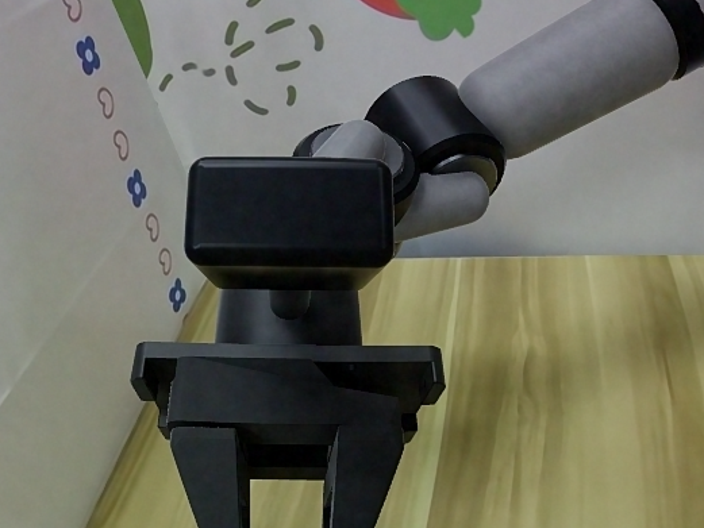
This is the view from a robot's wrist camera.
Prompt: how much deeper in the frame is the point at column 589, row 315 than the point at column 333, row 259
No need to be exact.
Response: 35 centimetres farther.

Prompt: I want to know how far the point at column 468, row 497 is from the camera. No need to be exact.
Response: Looks like 36 centimetres.

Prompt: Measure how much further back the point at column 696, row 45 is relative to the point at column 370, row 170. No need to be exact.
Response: The point at column 696, row 45 is 12 centimetres farther back.

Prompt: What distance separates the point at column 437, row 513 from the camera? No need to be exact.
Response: It's roughly 36 centimetres from the lens.

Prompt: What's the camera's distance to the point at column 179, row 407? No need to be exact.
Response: Roughly 15 centimetres.

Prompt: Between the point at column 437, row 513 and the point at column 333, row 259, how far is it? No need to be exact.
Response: Best guess: 32 centimetres.

